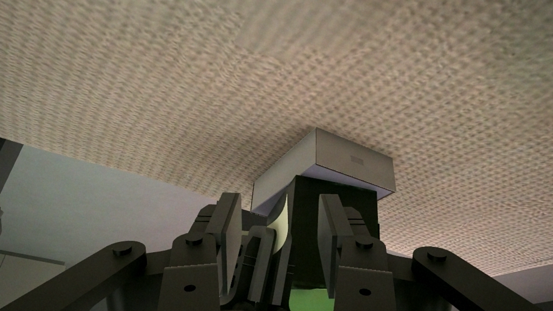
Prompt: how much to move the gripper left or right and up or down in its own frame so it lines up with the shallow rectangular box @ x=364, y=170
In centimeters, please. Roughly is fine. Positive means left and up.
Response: -8, -5

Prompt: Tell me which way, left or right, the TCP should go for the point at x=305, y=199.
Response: right

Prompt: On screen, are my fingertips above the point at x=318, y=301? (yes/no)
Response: yes

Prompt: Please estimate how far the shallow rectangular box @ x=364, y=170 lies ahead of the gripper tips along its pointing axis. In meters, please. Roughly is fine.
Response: 0.22

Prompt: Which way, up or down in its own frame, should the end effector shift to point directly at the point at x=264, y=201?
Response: down

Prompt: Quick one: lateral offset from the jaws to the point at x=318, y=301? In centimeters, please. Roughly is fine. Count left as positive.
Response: -3

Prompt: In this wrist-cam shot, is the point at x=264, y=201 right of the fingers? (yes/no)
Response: no

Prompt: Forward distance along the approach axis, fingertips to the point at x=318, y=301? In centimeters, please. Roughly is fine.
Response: 14

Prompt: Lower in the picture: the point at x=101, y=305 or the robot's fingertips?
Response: the point at x=101, y=305

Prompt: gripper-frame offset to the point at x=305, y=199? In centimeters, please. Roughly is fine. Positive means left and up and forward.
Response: -2, -7, 20

